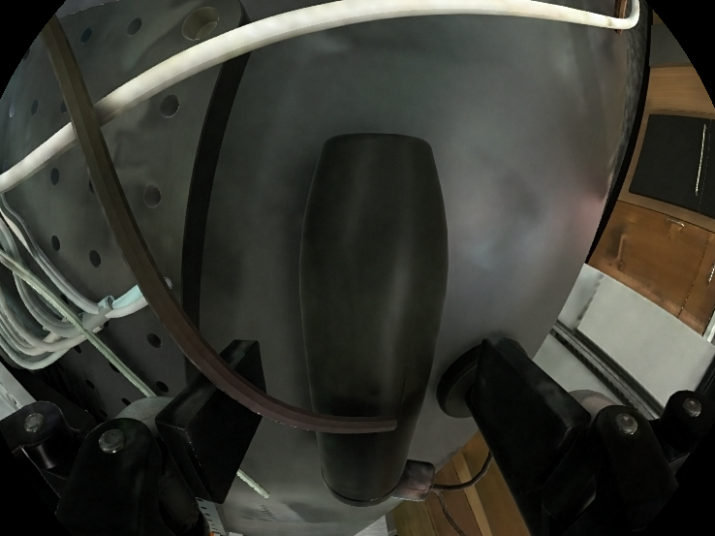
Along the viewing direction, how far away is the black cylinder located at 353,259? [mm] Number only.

51

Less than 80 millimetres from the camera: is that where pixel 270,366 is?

no

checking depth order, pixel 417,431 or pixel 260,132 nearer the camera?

pixel 260,132

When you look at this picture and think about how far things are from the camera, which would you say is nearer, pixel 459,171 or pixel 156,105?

pixel 156,105

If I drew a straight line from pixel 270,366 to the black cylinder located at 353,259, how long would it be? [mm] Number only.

76

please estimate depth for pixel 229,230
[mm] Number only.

80

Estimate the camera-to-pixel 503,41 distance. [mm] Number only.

65

